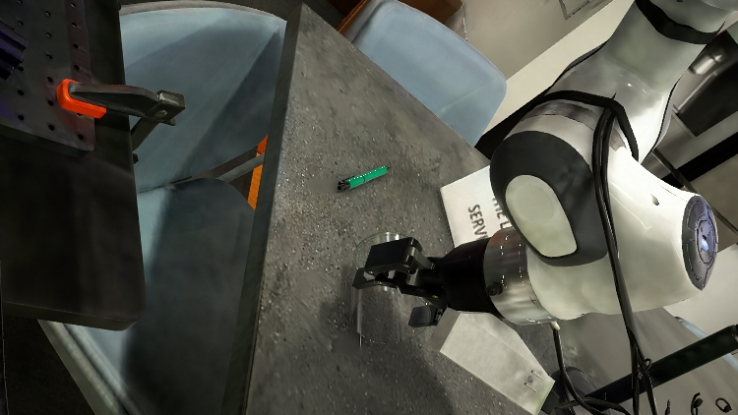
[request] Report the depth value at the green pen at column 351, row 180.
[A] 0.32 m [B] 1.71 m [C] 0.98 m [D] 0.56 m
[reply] C
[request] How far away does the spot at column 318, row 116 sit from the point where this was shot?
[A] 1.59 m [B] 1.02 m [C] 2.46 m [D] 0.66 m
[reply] B
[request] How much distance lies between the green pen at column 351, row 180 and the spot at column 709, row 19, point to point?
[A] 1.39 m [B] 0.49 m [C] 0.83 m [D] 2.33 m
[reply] B
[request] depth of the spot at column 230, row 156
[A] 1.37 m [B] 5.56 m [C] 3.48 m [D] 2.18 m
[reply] A
